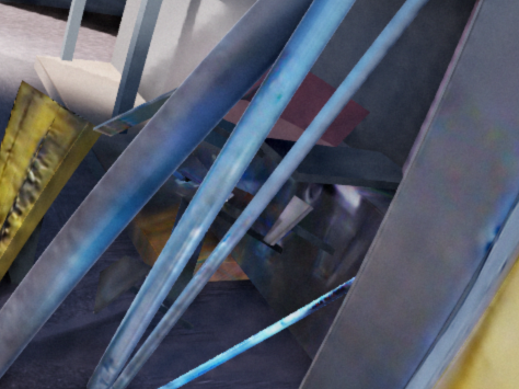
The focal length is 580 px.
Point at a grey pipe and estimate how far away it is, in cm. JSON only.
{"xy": [214, 78], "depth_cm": 47.5}
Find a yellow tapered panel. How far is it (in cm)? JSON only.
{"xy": [16, 213], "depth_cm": 78.0}
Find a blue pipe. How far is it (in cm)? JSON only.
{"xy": [316, 23], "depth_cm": 42.5}
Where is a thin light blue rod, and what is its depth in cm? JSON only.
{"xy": [228, 353], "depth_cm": 65.9}
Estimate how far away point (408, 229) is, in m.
0.42
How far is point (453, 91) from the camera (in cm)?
36.5
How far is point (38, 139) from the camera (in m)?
0.76
